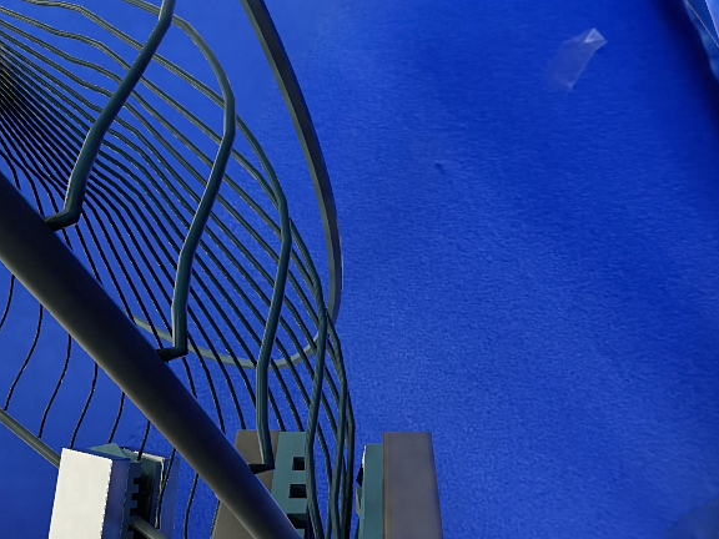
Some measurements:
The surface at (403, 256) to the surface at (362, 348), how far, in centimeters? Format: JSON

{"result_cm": 5.5}

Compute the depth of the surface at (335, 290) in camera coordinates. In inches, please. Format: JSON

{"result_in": 4.9}

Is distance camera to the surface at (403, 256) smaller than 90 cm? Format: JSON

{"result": true}

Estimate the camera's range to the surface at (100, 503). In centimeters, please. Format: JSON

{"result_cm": 21.3}

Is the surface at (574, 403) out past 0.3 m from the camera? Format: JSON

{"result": true}

